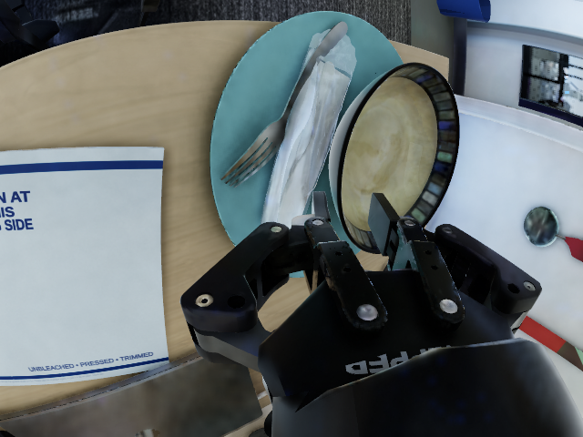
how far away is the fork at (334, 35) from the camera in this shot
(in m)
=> Approximately 0.201 m.
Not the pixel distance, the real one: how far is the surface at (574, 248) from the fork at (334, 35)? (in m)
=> My estimate is 0.537 m.
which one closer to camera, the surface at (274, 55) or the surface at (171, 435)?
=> The surface at (274, 55), by the look of it.
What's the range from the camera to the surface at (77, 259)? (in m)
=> Looks like 0.165 m.
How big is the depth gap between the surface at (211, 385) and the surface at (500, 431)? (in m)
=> Something like 0.272 m.
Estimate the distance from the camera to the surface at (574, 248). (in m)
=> It's roughly 0.315 m from the lens.
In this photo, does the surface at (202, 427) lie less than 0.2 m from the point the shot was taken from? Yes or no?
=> no
